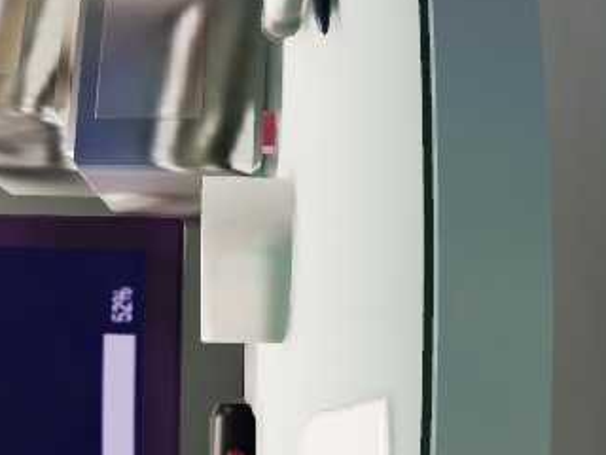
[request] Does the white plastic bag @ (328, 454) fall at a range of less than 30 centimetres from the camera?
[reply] Yes.
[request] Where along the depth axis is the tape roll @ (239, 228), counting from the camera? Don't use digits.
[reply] Thirty-six centimetres.
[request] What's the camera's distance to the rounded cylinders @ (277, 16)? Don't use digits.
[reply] Thirty-three centimetres.
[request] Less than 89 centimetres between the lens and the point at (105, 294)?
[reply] Yes.
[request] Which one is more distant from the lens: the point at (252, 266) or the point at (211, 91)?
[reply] The point at (211, 91).
